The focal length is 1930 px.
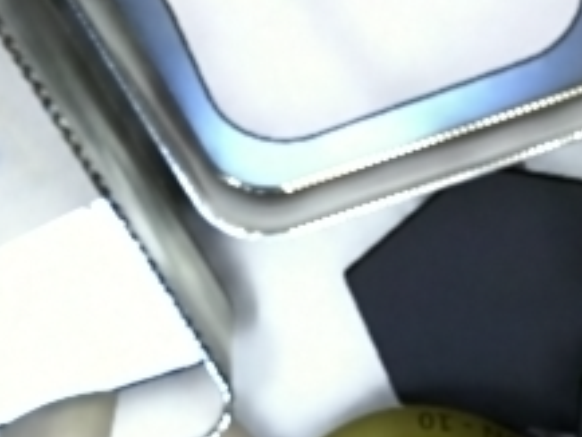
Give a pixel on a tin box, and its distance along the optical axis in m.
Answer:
[49,341], 0.334 m

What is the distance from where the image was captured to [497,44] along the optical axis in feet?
0.962

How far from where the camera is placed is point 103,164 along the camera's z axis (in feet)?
0.952

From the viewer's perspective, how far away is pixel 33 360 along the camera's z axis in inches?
13.27

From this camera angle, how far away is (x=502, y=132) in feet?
0.987

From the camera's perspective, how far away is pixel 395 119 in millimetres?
304

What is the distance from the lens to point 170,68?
0.977 feet

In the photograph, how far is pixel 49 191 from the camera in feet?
0.991

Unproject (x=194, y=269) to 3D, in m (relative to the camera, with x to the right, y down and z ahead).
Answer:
(-0.016, 0.008, 0.315)

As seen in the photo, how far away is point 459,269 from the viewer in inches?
12.72
